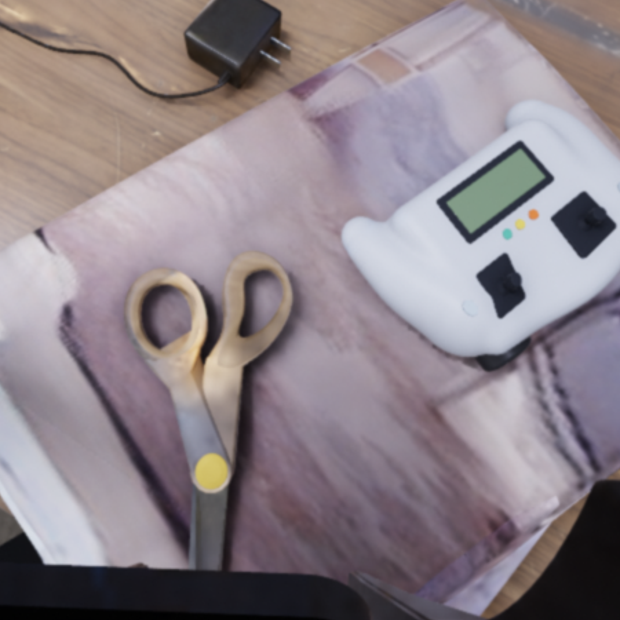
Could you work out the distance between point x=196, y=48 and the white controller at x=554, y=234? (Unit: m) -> The straight-line distance between point x=196, y=48 and the white controller at x=554, y=234 is 0.24 m.
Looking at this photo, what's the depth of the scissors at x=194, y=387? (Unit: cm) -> The z-distance from the camera to the scissors at x=194, y=387 is 27 cm.
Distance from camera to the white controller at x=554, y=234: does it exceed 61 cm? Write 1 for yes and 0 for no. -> 0
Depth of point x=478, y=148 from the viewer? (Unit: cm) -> From the viewpoint of this photo, point x=478, y=148 is 33 cm away.
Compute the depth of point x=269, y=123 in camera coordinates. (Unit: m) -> The distance from the camera to point x=269, y=123 is 0.32 m.
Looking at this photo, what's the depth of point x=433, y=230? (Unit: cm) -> The estimated depth of point x=433, y=230 from the camera is 27 cm.
